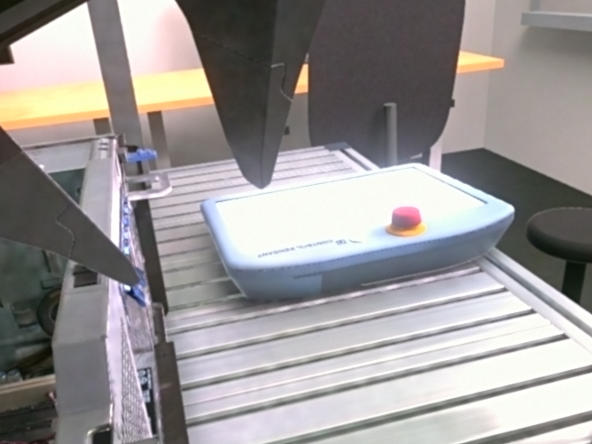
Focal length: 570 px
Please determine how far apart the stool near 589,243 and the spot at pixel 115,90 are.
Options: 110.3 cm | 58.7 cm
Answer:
110.3 cm
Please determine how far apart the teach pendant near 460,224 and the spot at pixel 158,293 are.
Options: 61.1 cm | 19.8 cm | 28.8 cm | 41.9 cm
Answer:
28.8 cm
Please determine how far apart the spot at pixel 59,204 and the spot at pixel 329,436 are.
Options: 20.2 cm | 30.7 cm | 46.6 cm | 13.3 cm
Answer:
30.7 cm
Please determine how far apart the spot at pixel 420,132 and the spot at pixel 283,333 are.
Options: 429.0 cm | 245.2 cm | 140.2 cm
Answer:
140.2 cm
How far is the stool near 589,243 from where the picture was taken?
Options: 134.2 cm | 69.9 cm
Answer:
134.2 cm
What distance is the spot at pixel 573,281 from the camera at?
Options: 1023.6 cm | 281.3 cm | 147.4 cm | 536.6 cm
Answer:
147.4 cm
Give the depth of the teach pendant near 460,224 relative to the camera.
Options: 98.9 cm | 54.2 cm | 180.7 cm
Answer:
54.2 cm
